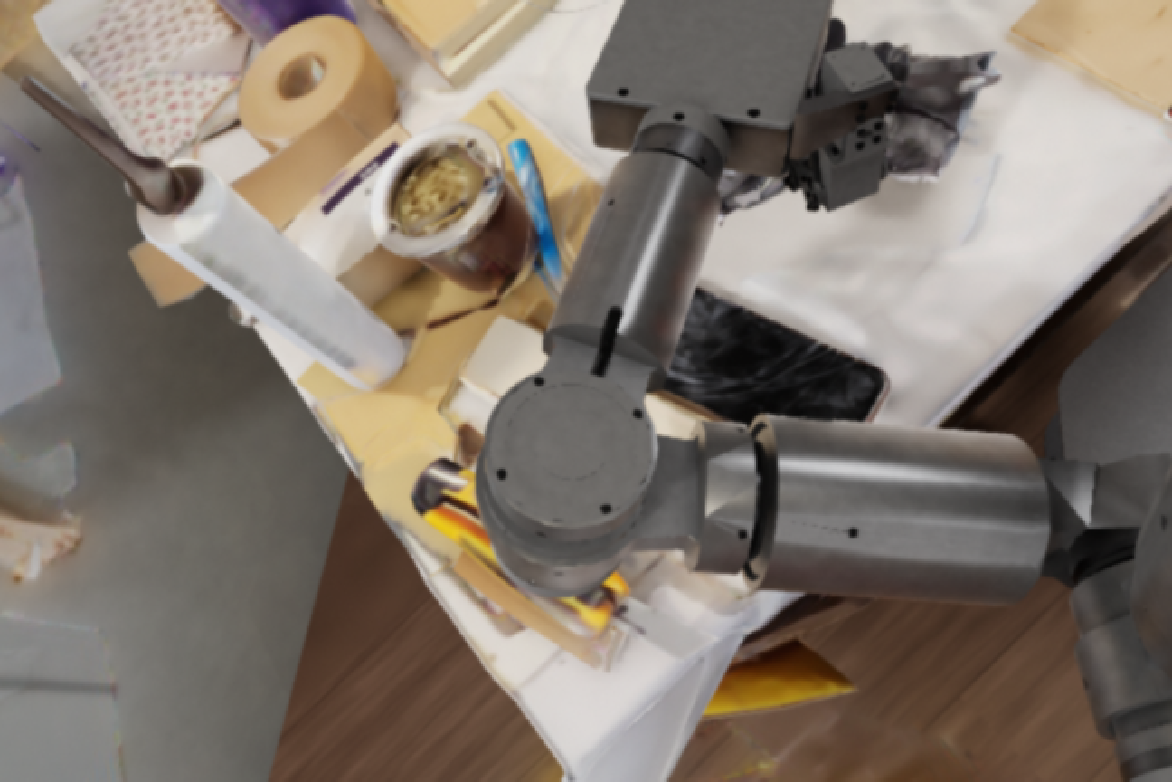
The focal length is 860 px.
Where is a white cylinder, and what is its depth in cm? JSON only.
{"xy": [201, 236], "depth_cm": 46.1}
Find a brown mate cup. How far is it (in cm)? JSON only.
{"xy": [458, 189], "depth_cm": 56.8}
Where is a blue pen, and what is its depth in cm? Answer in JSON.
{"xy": [516, 149], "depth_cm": 66.1}
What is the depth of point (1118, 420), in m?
1.002
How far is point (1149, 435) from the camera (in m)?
0.985
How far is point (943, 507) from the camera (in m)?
0.328
